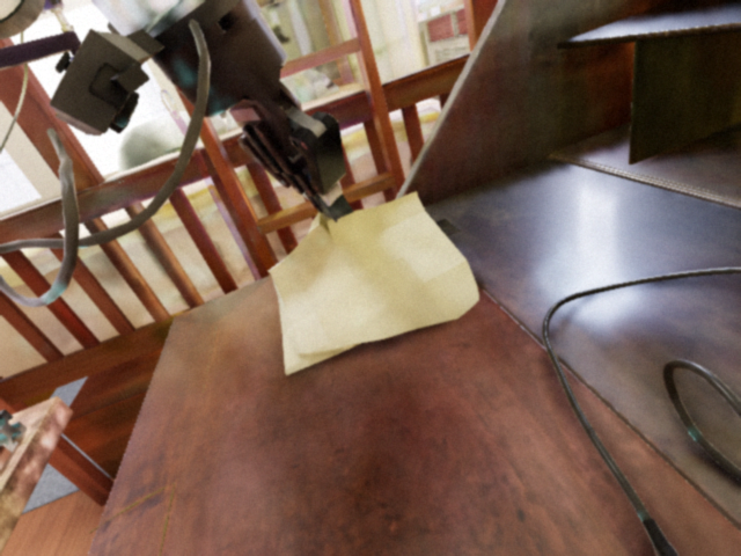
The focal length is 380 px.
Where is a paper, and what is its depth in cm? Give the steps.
Pixel: (356, 256)
Edges: (277, 302), (452, 244)
Size in pixels = sqrt((452 - 277)**2 + (302 - 244)**2) = 184 px
Physical size ~ 16.6 cm
Distance from the camera = focal length * physical size / size in pixels = 380 * 16.6 / 184 = 34.3 cm
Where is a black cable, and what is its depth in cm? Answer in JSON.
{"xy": [647, 522], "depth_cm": 15.3}
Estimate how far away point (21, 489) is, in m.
0.413
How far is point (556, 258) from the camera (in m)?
0.339
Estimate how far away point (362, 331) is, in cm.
31.6
